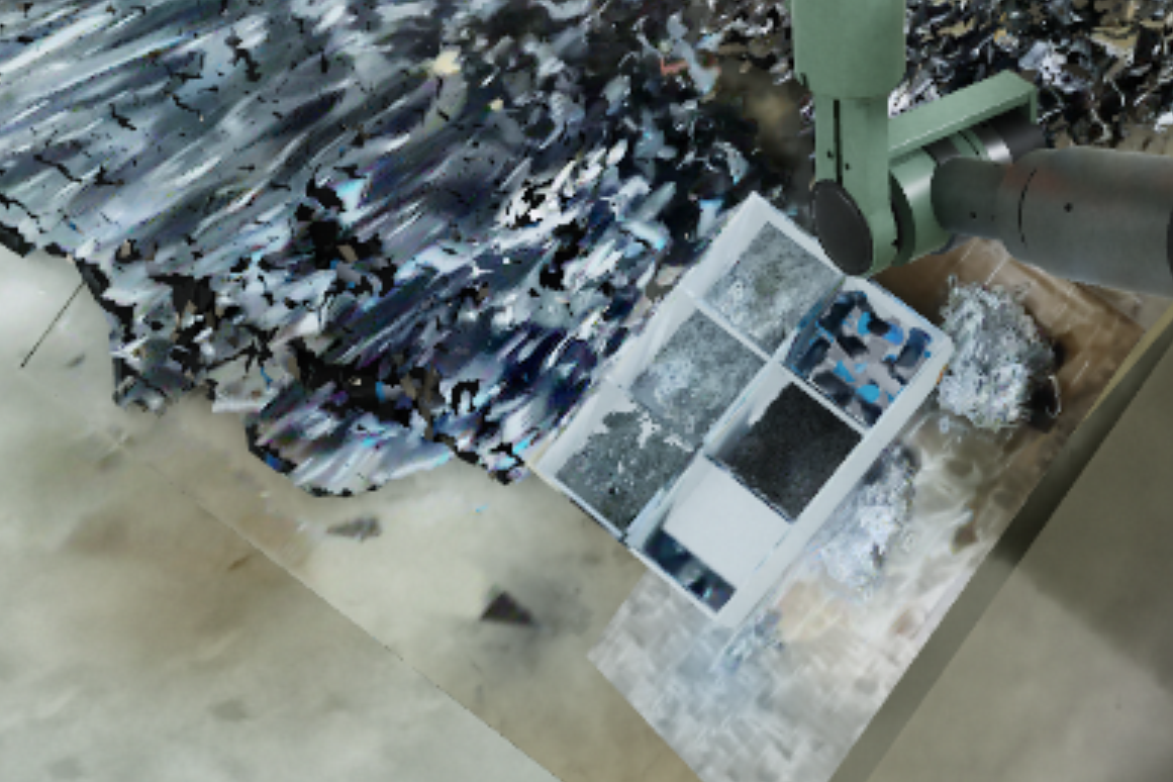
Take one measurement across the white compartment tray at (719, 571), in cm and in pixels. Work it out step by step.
Real size ≈ 18.1 cm
Edge pixels: (648, 327), (848, 492)
Size in the image = √((848 − 648)² + (492 − 327)²) = 259 px
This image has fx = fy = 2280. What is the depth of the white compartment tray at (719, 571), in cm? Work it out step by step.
Depth = focal length × real size ÷ size in the image = 2280 × 18.1 ÷ 259 = 159.3 cm
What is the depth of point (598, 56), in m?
1.563
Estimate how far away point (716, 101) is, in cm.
160.5
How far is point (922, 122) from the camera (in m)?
1.329
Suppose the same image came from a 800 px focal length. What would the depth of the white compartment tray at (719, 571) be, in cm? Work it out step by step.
Depth = focal length × real size ÷ size in the image = 800 × 18.1 ÷ 259 = 55.9 cm
